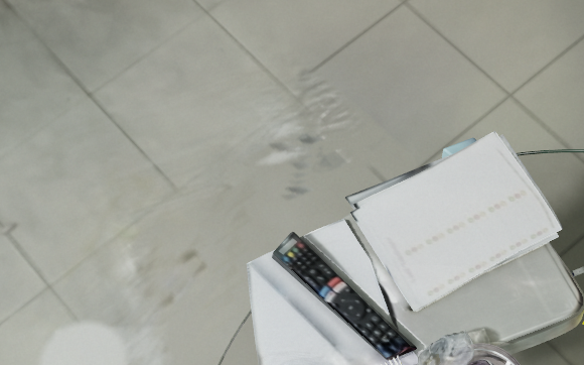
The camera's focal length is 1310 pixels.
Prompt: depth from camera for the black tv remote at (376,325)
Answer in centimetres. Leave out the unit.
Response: 153

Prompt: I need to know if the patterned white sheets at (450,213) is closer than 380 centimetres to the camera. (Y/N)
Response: Y

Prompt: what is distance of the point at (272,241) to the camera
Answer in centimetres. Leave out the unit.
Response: 249

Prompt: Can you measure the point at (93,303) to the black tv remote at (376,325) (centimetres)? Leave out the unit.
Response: 104

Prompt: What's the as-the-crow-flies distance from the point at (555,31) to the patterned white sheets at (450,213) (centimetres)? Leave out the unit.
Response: 116

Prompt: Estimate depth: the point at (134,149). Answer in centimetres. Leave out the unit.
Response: 261

